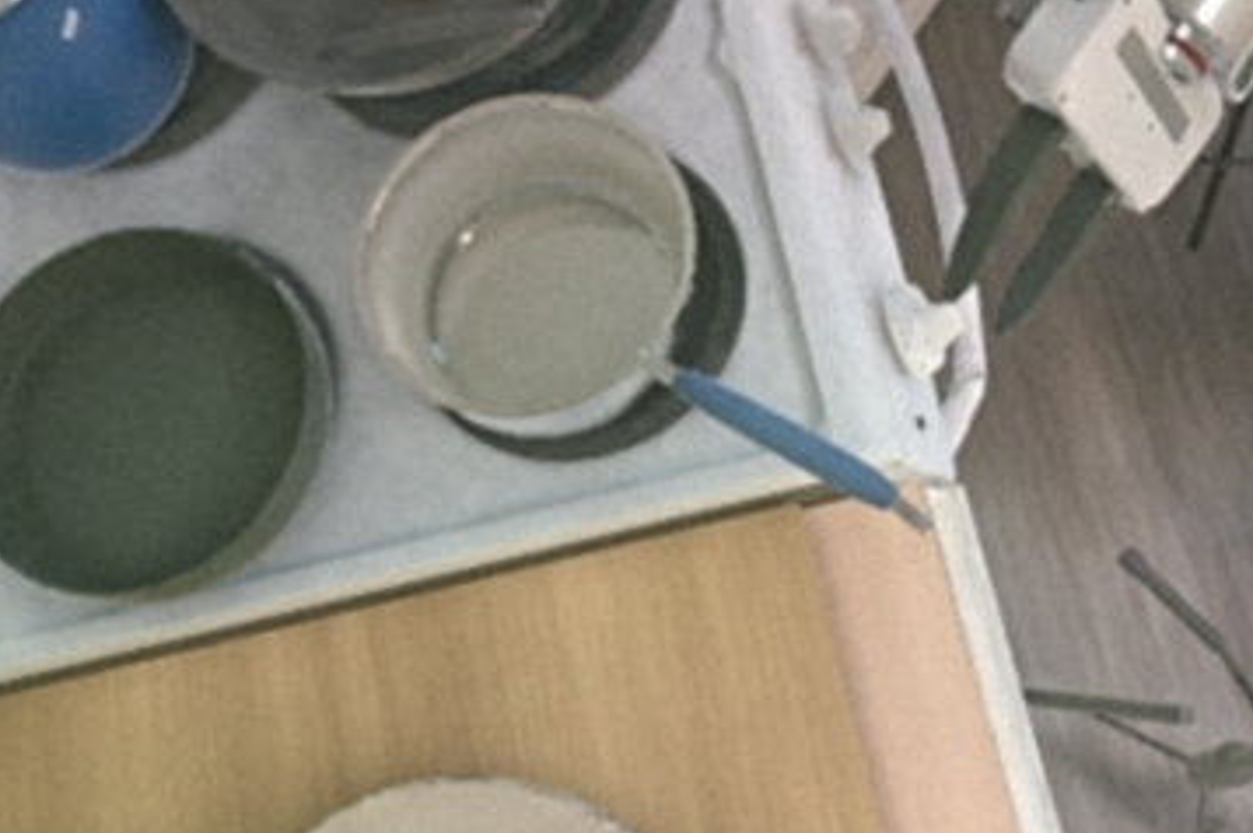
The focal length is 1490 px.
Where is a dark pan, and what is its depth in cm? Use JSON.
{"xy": [148, 376], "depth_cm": 81.5}
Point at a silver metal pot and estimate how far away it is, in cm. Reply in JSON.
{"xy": [579, 211], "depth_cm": 81.0}
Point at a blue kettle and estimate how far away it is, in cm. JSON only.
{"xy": [78, 33], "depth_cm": 78.7}
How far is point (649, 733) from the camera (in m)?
0.767
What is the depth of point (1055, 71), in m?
0.709
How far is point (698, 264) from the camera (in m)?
0.811
